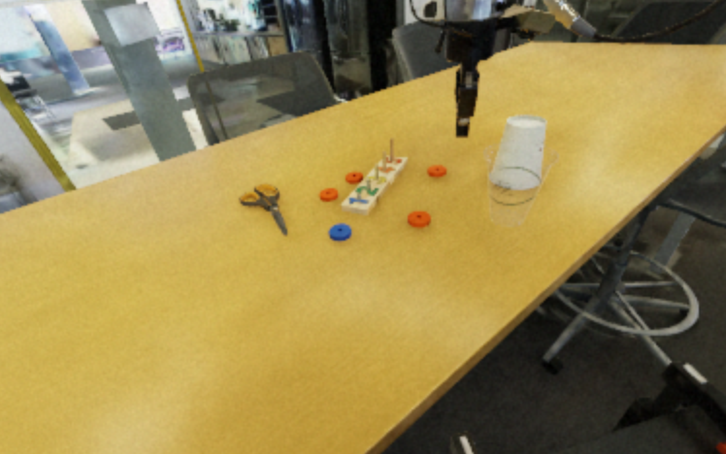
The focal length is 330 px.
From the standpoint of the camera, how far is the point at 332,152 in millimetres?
815

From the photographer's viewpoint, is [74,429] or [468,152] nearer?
[74,429]

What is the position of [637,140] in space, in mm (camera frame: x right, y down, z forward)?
(565, -179, 711)

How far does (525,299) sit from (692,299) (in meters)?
1.35

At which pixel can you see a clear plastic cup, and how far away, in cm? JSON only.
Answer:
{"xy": [528, 173], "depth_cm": 43.9}

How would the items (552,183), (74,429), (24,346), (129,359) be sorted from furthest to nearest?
(552,183), (24,346), (129,359), (74,429)

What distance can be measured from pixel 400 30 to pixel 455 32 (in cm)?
108.4

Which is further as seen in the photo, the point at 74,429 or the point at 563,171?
the point at 563,171

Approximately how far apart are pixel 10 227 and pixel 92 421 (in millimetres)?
619

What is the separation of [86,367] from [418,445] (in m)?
1.13

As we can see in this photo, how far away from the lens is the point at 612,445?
0.32 m

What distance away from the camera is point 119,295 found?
460 mm

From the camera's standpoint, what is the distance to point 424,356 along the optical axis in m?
0.35

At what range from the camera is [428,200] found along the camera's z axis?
596mm

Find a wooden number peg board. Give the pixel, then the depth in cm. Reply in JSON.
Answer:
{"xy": [385, 169], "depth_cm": 67.8}

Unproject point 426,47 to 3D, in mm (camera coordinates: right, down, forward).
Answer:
(278, -823, 1508)

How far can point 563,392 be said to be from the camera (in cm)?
128.2

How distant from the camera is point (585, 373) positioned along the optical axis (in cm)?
133.6

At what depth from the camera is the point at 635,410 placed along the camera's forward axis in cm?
38.4
